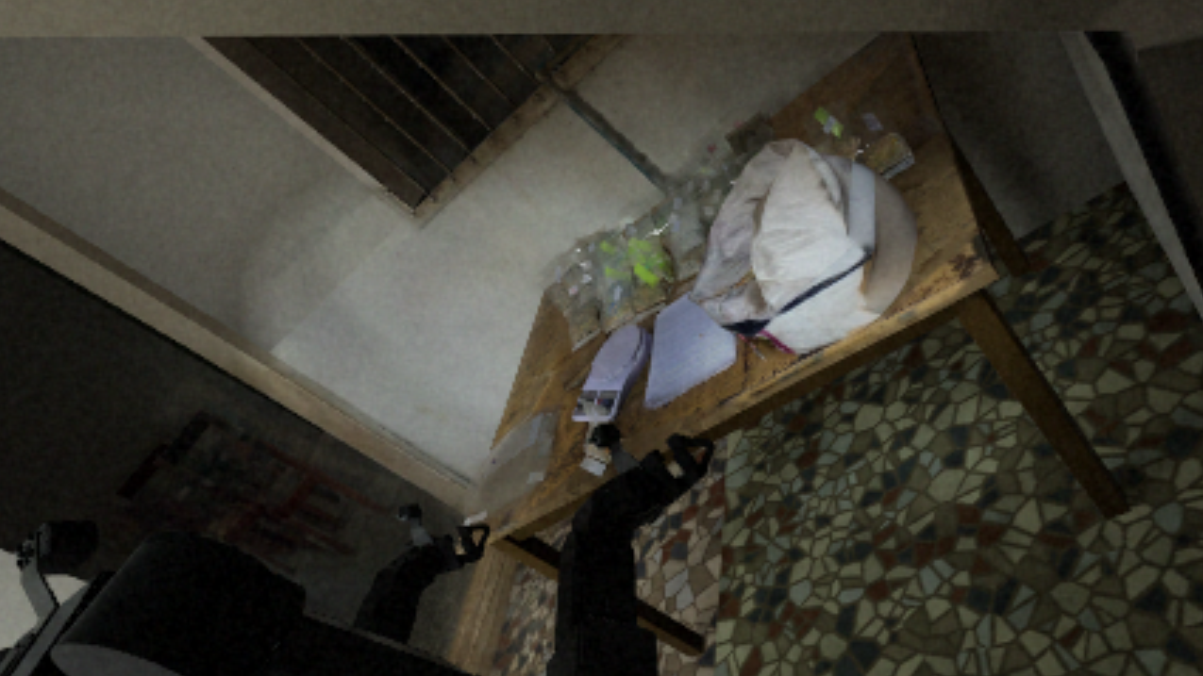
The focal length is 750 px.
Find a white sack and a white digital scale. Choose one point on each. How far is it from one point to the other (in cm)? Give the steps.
White sack: pixel (793, 205), depth ≈ 110.6 cm
White digital scale: pixel (615, 354), depth ≈ 159.5 cm
Difference in the image plane ≈ 36.7 cm
Depth difference = 159.5 − 110.6 = 48.9 cm
Distance = √(difference in the image plane² + depth difference²) = √(36.7² + 48.9²) = 61.1 cm
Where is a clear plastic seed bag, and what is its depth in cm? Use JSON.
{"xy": [683, 239], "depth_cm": 164.8}
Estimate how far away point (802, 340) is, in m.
1.201
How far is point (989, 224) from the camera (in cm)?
194.6
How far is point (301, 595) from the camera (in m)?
0.617
